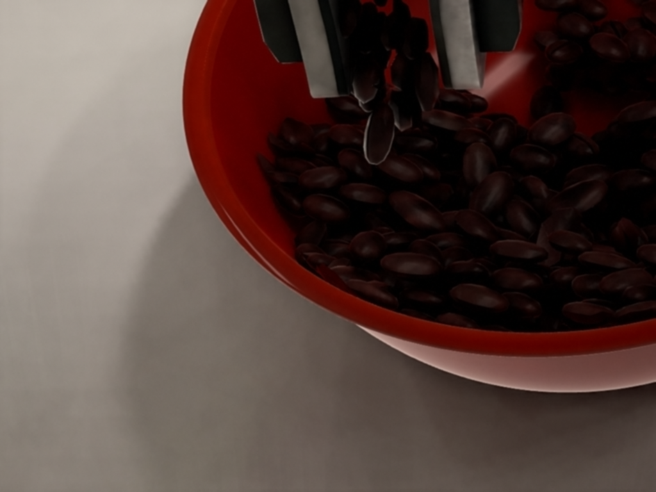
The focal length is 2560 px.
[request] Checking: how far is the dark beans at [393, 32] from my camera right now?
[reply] Approximately 43.6 cm.
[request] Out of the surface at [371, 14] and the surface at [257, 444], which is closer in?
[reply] The surface at [371, 14].
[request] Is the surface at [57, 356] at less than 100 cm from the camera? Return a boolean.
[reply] True
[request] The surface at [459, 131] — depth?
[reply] Approximately 56.8 cm.
